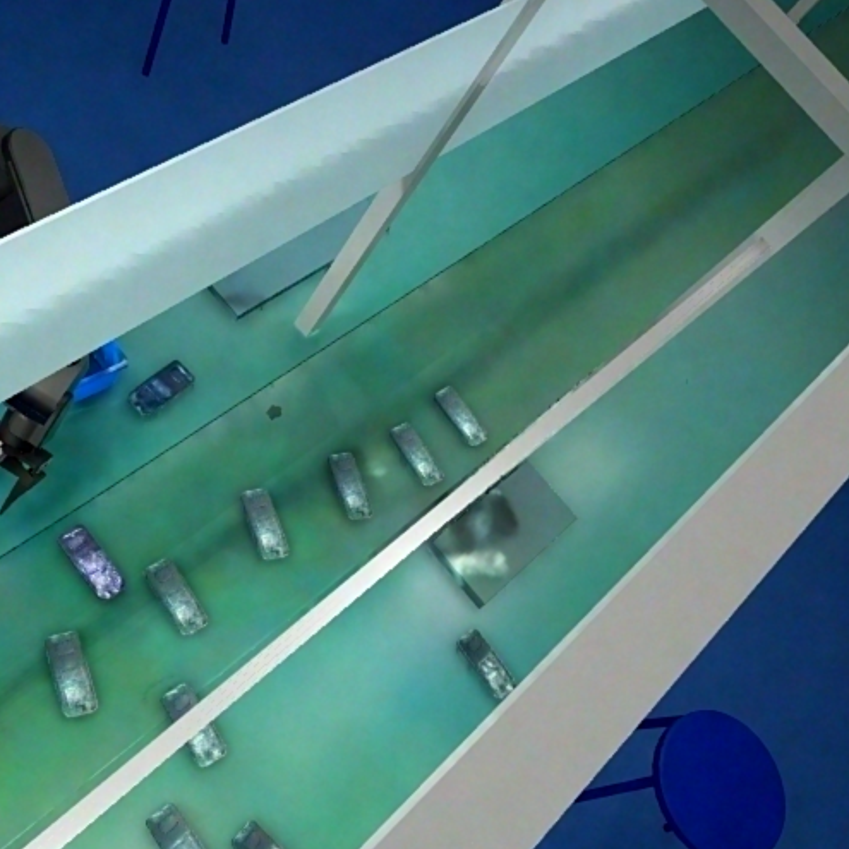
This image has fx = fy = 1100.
Give your best guess for how wide the grey rectangular slab at (486, 561) is. Use a full sentence. -> The width of the grey rectangular slab at (486, 561) is about 0.13 m.
What distance is the grey rectangular slab at (486, 561) from the camera at? Use a full sentence. -> The z-distance from the camera to the grey rectangular slab at (486, 561) is 1.80 m.
